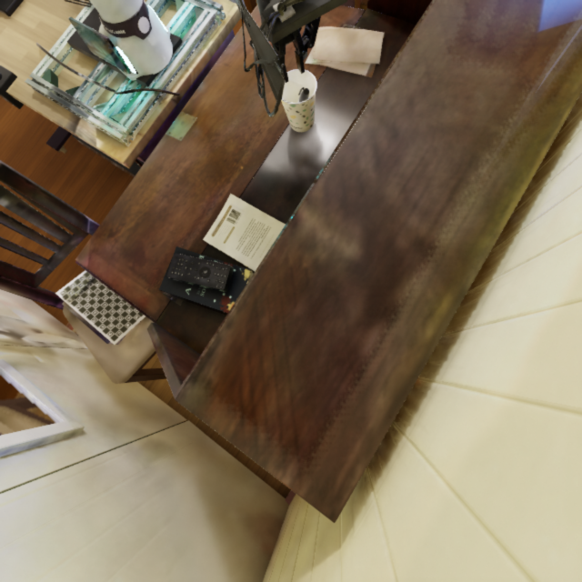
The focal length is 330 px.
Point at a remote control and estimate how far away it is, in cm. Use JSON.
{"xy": [181, 269], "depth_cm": 74.0}
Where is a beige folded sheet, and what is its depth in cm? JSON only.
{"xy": [363, 49], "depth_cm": 84.2}
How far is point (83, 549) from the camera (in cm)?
68.4
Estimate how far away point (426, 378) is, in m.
0.51
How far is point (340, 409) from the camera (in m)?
0.44
